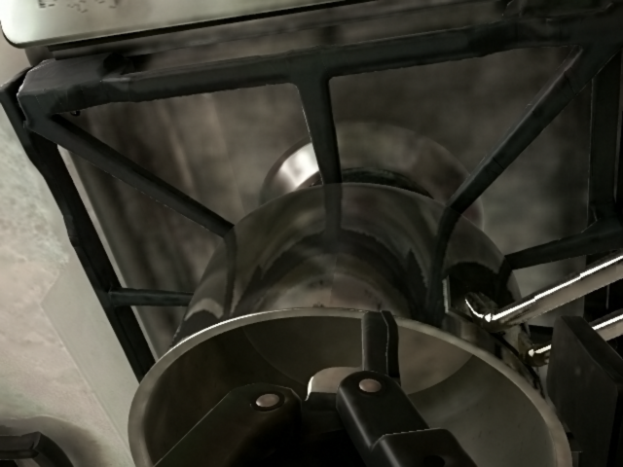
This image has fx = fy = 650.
Q1. gripper pushed 100mm where it points... still short of the spot at (x=602, y=90)?
A1. yes

Q2. gripper pushed 60mm where it points... still short of the spot at (x=497, y=413)?
A2. yes

Q3. gripper pushed 400mm where it points... still short of the spot at (x=349, y=116)?
A3. no

Q4. Move the jaws to point at the spot at (x=497, y=413): how far each way in millimetres? Number only. Positive means right and up.
A4. +48, -98

Q5. Looking at this wrist-camera photo, should the end effector go up or down to be pointed right at the spot at (x=349, y=116)?
A5. up

Q6. Is the spot at (x=349, y=116) on the left or right of the gripper as seen in the photo?
A6. left

Q7. How far laterally do the gripper fingers have to travel to be aligned with the spot at (x=602, y=90) in millimetres? Number only. Positive means right.
A7. +84

Q8. How far up or down in the gripper frame must the TCP shift to be aligned with the spot at (x=602, y=90) in millimetres? Number only. Use signs: + is up.
A8. +59

